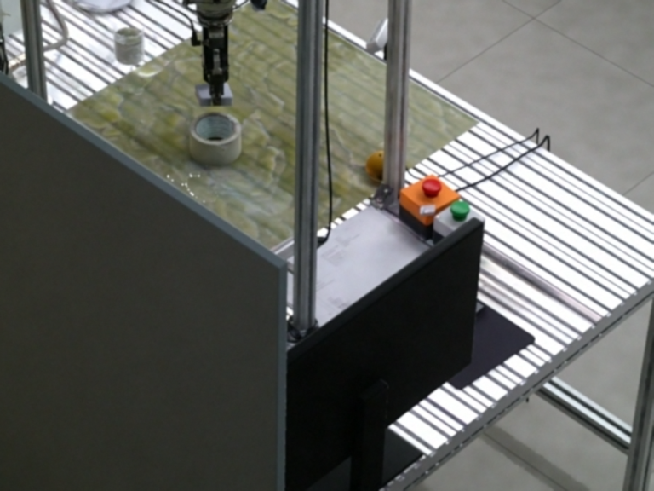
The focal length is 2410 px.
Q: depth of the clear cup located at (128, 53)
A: Around 4.87m
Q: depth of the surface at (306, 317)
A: Around 4.28m
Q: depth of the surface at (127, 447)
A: Around 3.85m
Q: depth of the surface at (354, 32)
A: Around 6.22m
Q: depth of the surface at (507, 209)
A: Around 4.62m
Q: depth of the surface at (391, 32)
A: Around 4.36m
